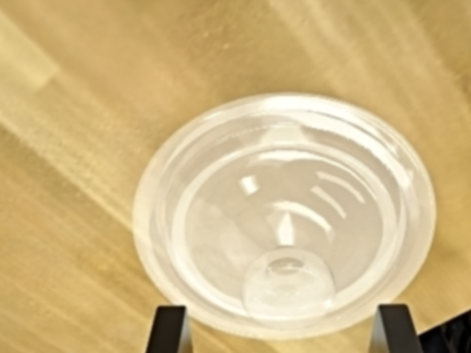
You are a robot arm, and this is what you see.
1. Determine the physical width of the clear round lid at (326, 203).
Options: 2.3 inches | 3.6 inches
3.6 inches
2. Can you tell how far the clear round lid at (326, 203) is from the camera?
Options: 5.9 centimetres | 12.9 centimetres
12.9 centimetres
